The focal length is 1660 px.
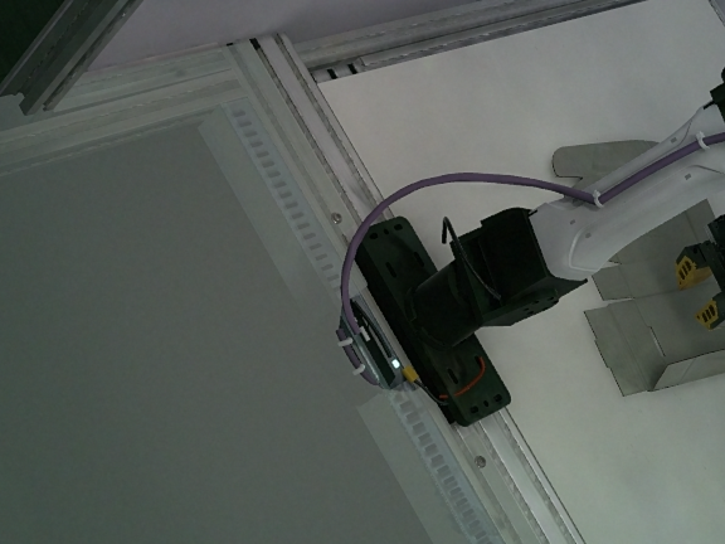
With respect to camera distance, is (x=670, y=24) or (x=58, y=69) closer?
(x=58, y=69)

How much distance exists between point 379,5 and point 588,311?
1.244ft

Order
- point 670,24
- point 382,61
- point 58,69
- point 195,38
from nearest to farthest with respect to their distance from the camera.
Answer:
point 58,69 < point 195,38 < point 382,61 < point 670,24

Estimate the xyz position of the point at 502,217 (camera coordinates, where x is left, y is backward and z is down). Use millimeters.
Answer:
(-121, -1438, -47)

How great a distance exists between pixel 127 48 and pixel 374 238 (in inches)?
10.92

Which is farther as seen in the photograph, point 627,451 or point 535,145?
point 535,145

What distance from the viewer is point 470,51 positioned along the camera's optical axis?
5.741ft

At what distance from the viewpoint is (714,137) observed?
1289mm

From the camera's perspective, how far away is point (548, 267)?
1.390m

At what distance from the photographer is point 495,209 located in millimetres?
1653

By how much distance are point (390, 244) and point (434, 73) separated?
264 mm

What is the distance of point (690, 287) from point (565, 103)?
9.79 inches

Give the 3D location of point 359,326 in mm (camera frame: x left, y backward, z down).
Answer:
(3, -1481, 49)

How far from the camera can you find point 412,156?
161.8 cm

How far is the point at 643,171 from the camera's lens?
1327 mm

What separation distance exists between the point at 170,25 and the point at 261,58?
0.145 metres

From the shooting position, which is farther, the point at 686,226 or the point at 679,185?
the point at 686,226

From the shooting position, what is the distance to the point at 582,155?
1.771 metres

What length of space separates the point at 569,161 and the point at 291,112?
35.1 cm

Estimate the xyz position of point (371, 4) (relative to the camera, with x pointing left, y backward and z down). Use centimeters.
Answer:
(-1.0, -169.4, -27.2)

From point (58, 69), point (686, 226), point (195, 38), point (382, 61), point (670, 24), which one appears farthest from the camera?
point (670, 24)

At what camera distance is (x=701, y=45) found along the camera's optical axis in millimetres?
2021

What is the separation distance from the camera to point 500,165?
1.690 meters
